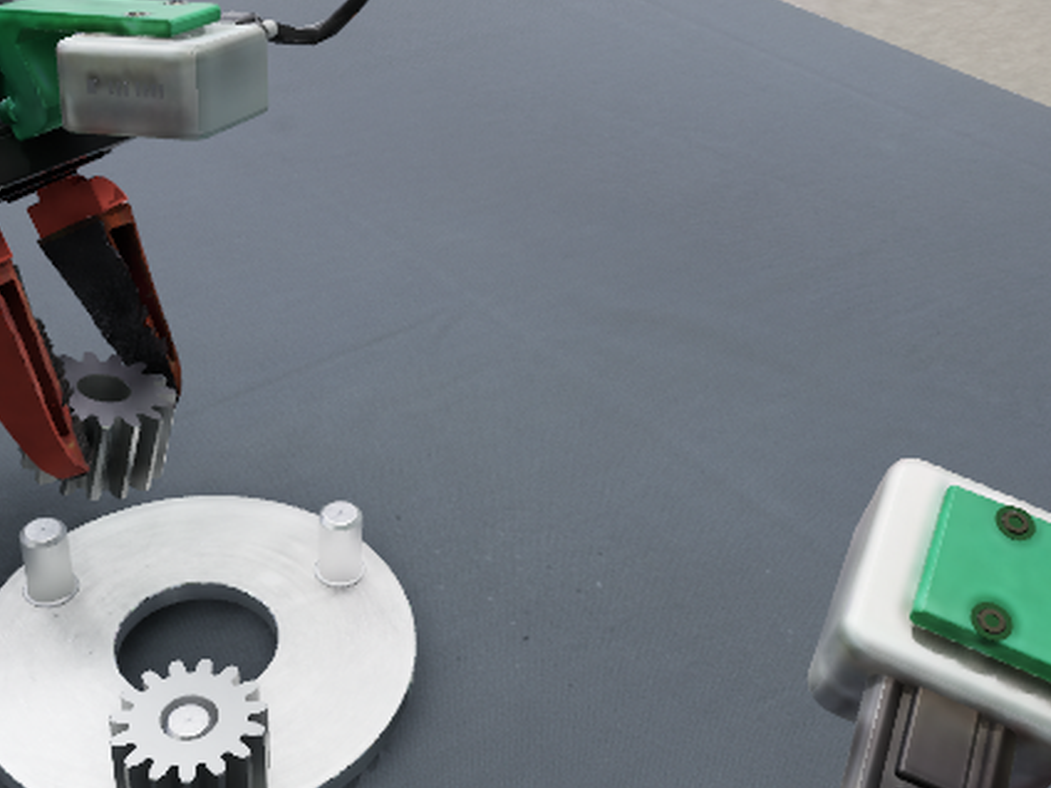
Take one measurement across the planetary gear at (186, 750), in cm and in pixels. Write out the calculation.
Real size ≈ 4.2 cm
Endpoints: (112, 750), (270, 750)
Size in the image = 270 - 112 = 158 px
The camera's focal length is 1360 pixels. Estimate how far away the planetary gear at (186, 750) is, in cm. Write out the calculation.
Distance from the camera = focal length · real size / size in the image = 1360 · 4.2 / 158 = 36.2 cm
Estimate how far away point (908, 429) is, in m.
0.557
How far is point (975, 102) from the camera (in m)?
0.848
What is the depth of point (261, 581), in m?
0.450
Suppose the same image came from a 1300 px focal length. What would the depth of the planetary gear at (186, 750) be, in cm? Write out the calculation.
Distance from the camera = focal length · real size / size in the image = 1300 · 4.2 / 158 = 34.6 cm
